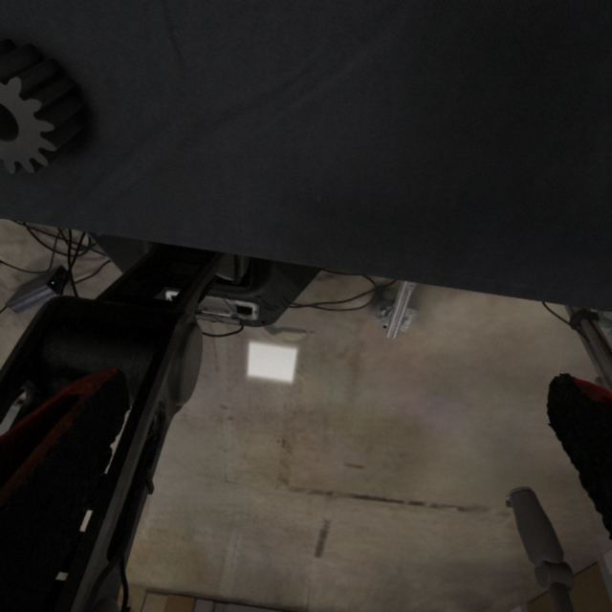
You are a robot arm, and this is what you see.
Prompt: which one is more distant the spot at [106, 50] or the spot at [103, 152]
Response: the spot at [103, 152]

Prompt: How far into the scene is the spot at [70, 97], counting from the camera?
Response: 18.1 centimeters

Prompt: how far away is the spot at [53, 568] from the camera in this shot
Response: 7.1 centimeters

Prompt: Please tell me the depth of the spot at [84, 278] as seen from the camera.
Response: 147.7 centimeters

Prompt: Of the two, the spot at [166, 59] and the spot at [502, 246], which is closest to the camera?
Response: the spot at [166, 59]

